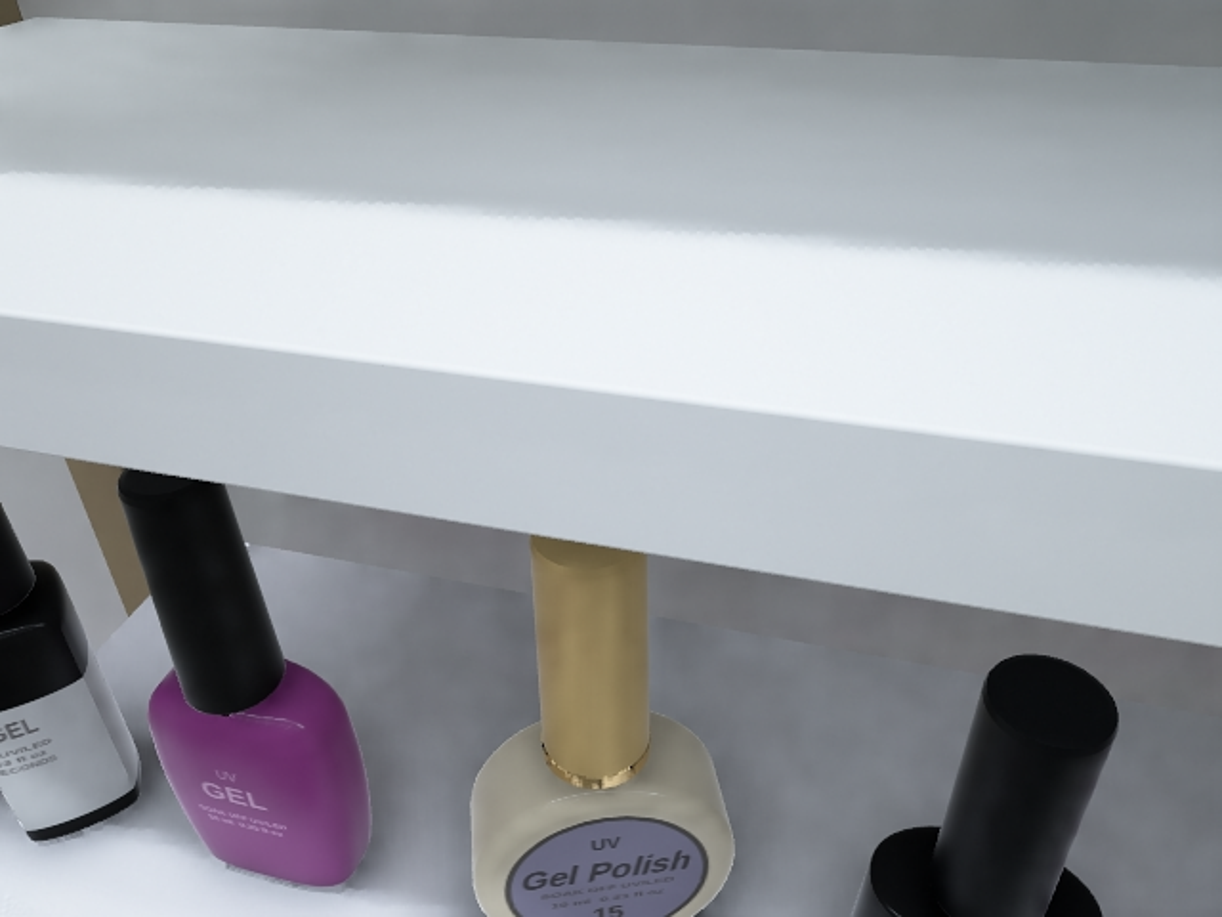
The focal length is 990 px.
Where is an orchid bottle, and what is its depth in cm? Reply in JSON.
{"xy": [239, 774], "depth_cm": 16.2}
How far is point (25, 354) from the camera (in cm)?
8.7
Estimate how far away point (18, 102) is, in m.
0.141
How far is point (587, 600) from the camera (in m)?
0.127
